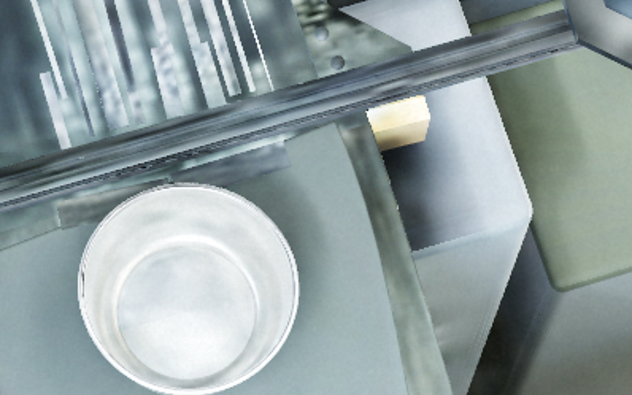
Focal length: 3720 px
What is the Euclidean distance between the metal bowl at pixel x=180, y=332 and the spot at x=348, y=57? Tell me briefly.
Looks like 0.19 m.
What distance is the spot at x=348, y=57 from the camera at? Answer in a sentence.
It's roughly 2.10 m from the lens.
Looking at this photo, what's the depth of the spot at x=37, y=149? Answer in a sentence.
The camera is 2.07 m from the spot at x=37, y=149.
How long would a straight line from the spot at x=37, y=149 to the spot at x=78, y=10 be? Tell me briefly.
Around 0.09 m, point to point.
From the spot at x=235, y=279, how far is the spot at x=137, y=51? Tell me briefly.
Around 0.14 m.
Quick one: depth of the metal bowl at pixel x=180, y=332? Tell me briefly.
About 2.04 m from the camera.
